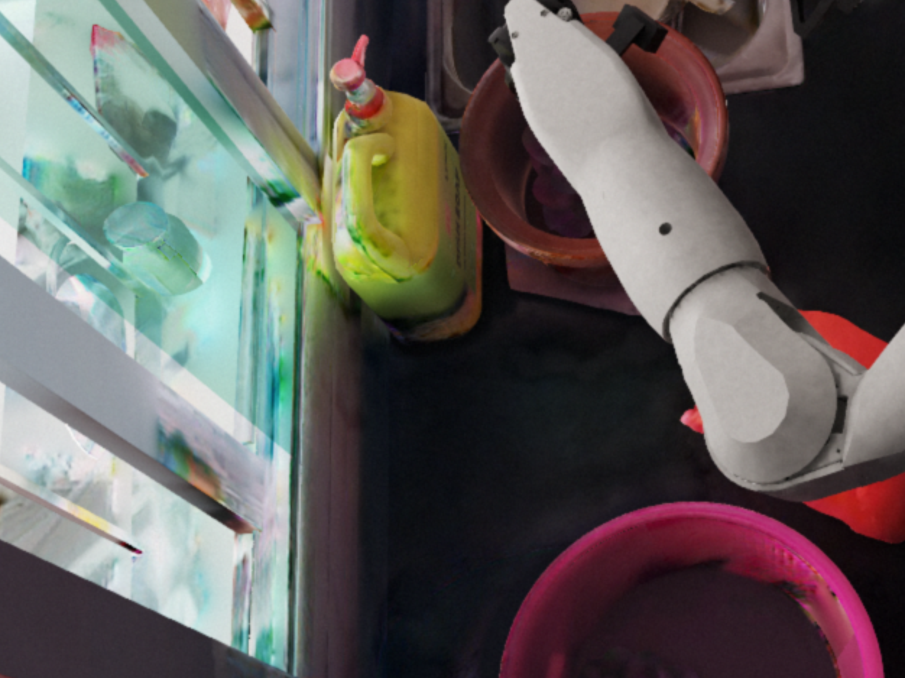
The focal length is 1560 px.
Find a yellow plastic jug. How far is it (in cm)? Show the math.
Location: (434, 229)
Edges: (405, 93), (409, 345)
Size in pixels = √((409 − 405)² + (345 − 93)²) = 252 px
Physical size ≈ 26.0 cm
Depth = focal length × physical size / size in pixels = 1560 × 26.0 / 252 = 161.0 cm
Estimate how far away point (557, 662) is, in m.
1.488
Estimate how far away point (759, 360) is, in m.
1.106
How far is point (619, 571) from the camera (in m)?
1.487
